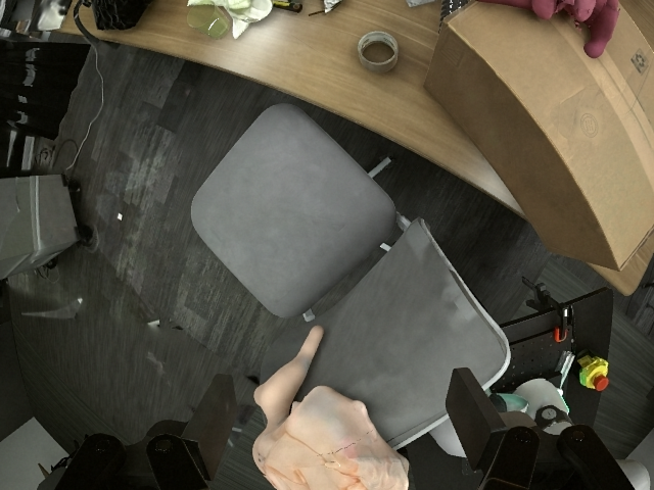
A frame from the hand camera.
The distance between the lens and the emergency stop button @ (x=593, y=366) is forty-nine centimetres.
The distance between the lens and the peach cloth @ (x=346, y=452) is thirty-two centimetres.
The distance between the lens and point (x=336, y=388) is forty-four centimetres.
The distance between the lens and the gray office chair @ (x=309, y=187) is seventy-nine centimetres.
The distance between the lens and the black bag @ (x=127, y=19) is fifty-eight centimetres.
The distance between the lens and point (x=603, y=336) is fifty-four centimetres.
